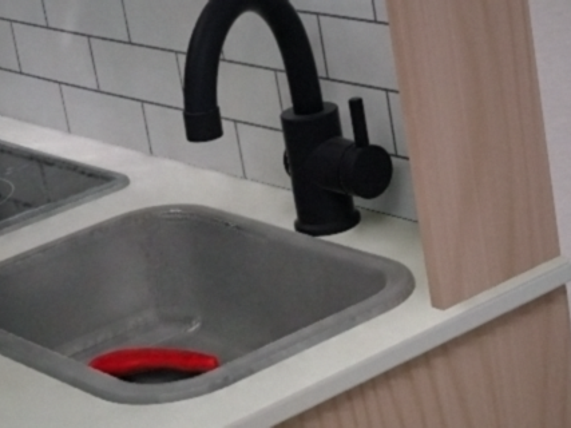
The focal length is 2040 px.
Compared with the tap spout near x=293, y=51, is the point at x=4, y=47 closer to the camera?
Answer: no
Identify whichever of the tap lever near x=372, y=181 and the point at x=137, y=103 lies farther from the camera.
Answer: the point at x=137, y=103
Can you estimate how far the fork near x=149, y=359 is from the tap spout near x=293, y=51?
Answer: 186 millimetres
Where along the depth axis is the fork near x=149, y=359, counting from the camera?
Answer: 1114 millimetres
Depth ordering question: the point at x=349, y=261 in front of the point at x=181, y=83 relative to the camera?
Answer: yes
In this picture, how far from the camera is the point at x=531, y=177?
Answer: 1000 millimetres
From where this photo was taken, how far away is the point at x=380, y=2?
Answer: 1063 millimetres
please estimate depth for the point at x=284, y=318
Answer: 1113 millimetres
